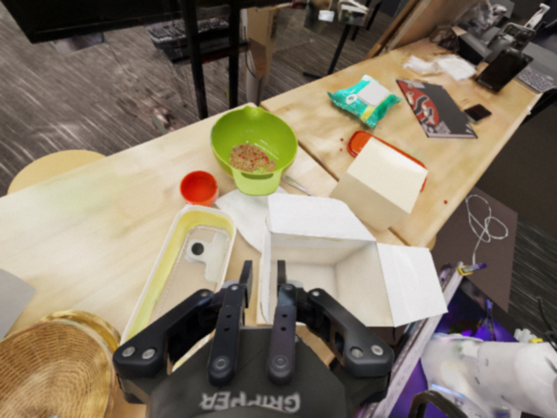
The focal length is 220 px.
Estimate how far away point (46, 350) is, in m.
0.287
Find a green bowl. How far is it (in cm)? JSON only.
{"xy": [255, 127], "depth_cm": 54.6}
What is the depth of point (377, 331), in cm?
134.0
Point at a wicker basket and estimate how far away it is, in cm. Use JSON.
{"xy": [93, 357], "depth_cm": 29.6}
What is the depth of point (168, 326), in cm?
11.9
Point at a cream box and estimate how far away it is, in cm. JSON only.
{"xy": [375, 192], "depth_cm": 45.0}
